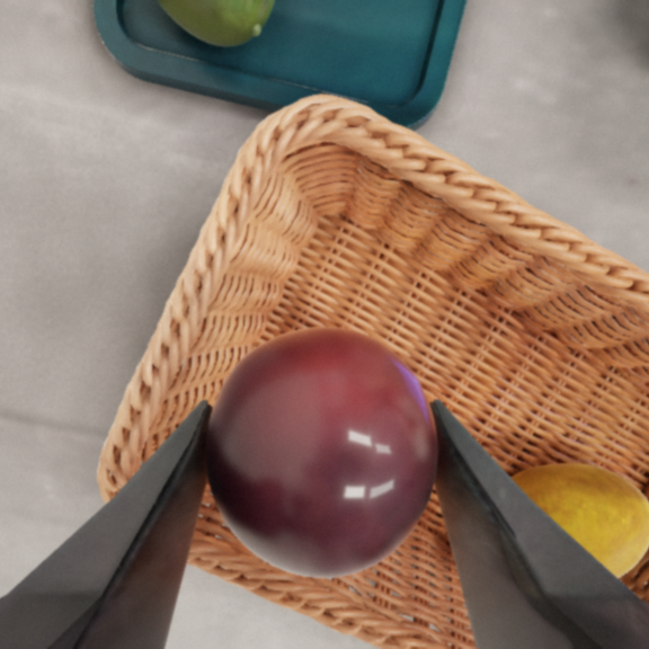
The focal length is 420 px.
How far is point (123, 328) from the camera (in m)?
0.227
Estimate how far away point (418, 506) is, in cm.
9.6
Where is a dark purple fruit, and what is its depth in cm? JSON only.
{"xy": [303, 408], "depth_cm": 9.0}
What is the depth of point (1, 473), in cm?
24.3
